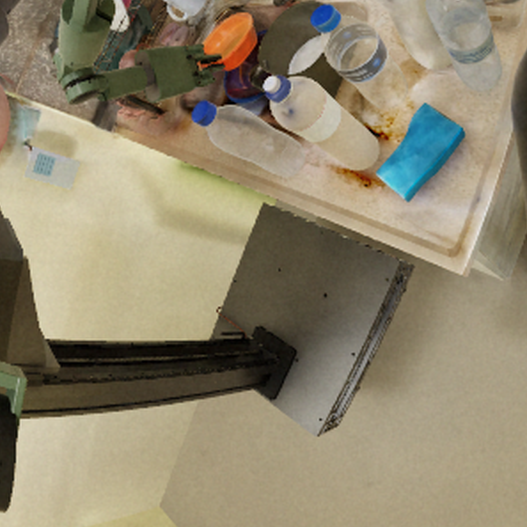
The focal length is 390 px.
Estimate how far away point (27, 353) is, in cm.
52.7
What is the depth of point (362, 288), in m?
1.061
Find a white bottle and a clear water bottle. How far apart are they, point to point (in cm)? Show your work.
White bottle: at (320, 128), depth ≈ 45.2 cm
Clear water bottle: at (355, 39), depth ≈ 43.4 cm
Offset in the image plane ≈ 11.7 cm
Depth offset = 45.2 - 43.4 = 1.8 cm
Total distance = sqrt(offset in the image plane^2 + depth offset^2) = sqrt(11.7^2 + 1.8^2) = 11.8 cm
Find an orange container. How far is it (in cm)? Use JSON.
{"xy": [228, 39], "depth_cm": 87.6}
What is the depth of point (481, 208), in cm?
46.6
